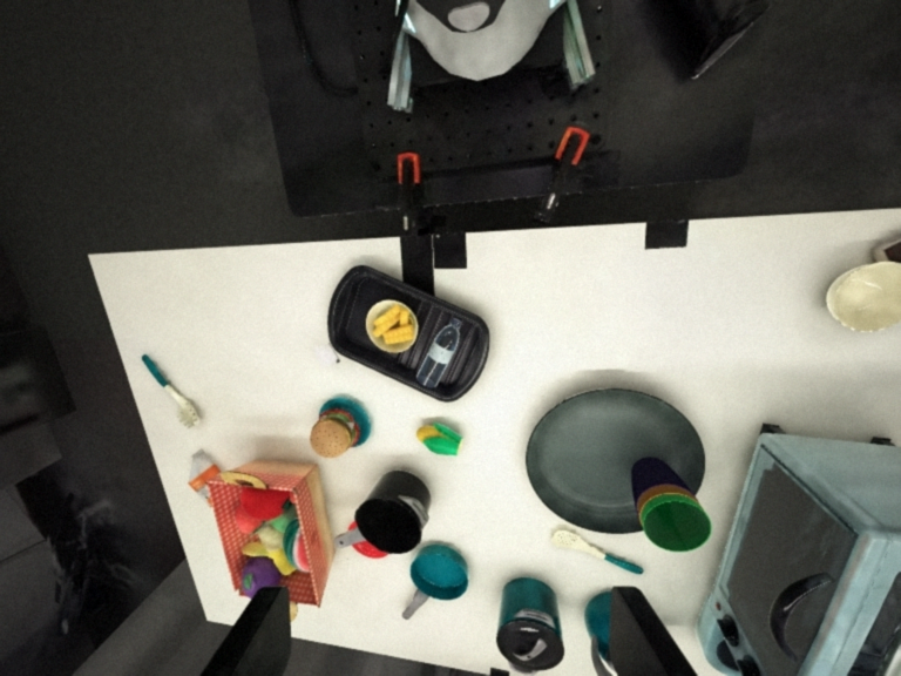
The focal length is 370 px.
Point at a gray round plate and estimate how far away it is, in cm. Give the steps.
Position in the image: (595, 492)
Opposite edges: (544, 504), (681, 413)
Span in pixels = sqrt((681 - 544)^2 + (504 - 413)^2) = 164 px
Actual span ≈ 25.2 cm
Depth = focal length * actual span / span in pixels = 370 * 25.2 / 164 = 56.9 cm
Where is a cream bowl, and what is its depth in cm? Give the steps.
Position in the image: (859, 305)
Opposite edges: (864, 265), (864, 332)
Span in pixels = 332 - 265 = 67 px
Actual span ≈ 8.0 cm
Depth = focal length * actual span / span in pixels = 370 * 8.0 / 67 = 44.2 cm
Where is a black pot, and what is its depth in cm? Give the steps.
Position in the image: (386, 515)
Opposite edges: (363, 501), (419, 542)
Span in pixels = sqrt((419 - 363)^2 + (542 - 501)^2) = 69 px
Actual span ≈ 12.1 cm
Depth = focal length * actual span / span in pixels = 370 * 12.1 / 69 = 64.9 cm
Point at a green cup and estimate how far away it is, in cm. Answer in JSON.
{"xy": [673, 522], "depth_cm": 50.8}
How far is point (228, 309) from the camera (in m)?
0.648
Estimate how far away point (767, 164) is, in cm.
106.4
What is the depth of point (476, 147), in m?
0.464
